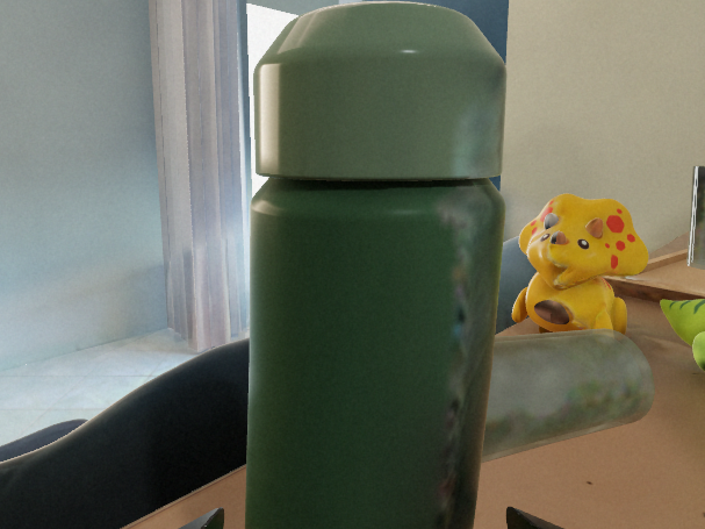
Prompt: Shift the hand to face the yellow toy dinosaur at pixel (570, 267): how much over and up or down?
Response: right by 0.184 meters, then up by 0.085 meters

Prompt: Gripper-to-point at (538, 284) alignment offset, please.
Response: right by 0.172 meters, then up by 0.072 meters

Prompt: Find: distance between gripper tips and the point at (595, 316).
Response: roughly 0.334 meters

